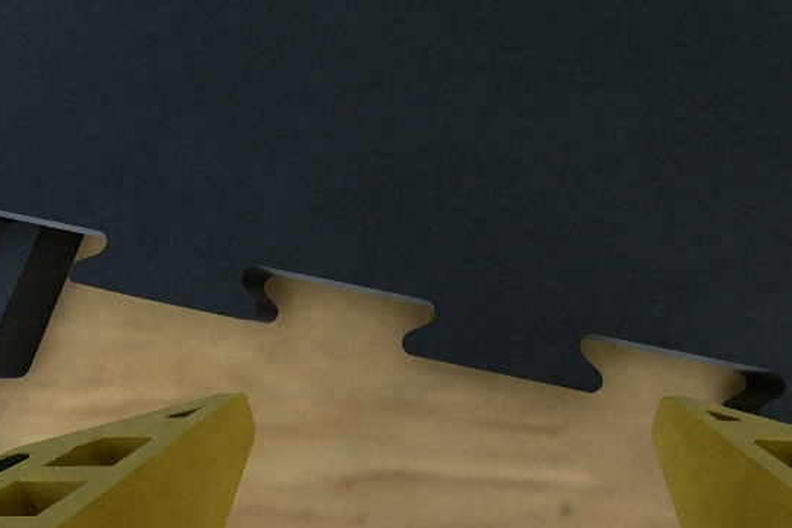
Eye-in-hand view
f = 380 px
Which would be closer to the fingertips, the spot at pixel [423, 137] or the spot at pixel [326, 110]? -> spot at pixel [423, 137]
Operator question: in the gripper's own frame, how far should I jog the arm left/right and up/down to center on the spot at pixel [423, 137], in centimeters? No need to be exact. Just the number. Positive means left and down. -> [1, -5]
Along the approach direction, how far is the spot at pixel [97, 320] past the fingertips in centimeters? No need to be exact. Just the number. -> 7
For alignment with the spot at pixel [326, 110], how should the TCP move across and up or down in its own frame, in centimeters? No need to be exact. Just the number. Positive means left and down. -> [5, -6]
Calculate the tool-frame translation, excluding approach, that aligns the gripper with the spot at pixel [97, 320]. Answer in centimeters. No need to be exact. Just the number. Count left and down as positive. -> [15, 2]
